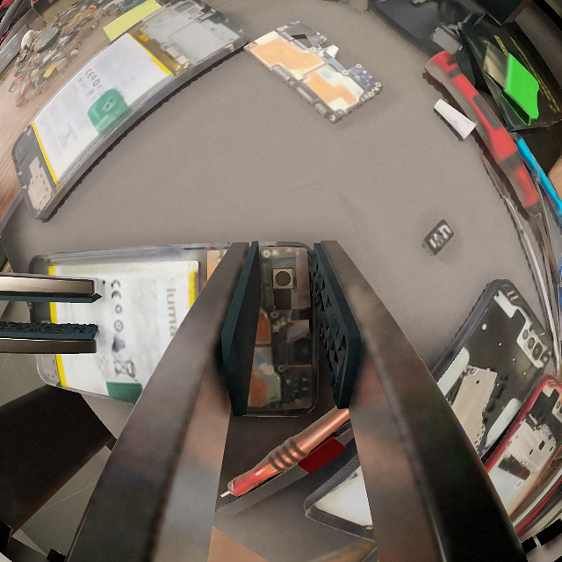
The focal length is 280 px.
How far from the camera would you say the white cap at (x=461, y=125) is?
The z-distance from the camera to the white cap at (x=461, y=125) is 102 millimeters.
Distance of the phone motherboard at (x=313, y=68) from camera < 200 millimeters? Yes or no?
Yes
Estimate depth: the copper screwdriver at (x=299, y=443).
The depth at the copper screwdriver at (x=299, y=443) is 107 millimeters.
